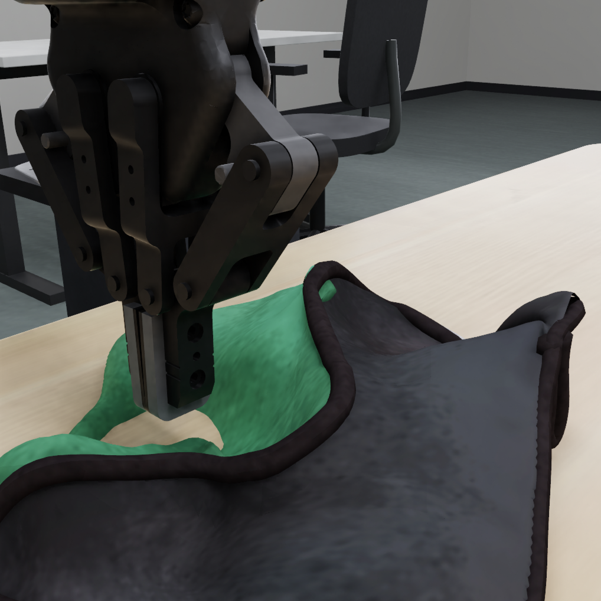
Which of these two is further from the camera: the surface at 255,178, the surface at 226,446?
the surface at 226,446
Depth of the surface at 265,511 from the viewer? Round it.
0.21 meters
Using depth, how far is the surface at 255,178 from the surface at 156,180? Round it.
0.04 meters
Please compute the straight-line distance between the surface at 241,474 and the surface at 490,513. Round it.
0.07 meters
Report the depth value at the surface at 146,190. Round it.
0.21 meters
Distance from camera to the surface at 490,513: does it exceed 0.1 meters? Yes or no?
yes
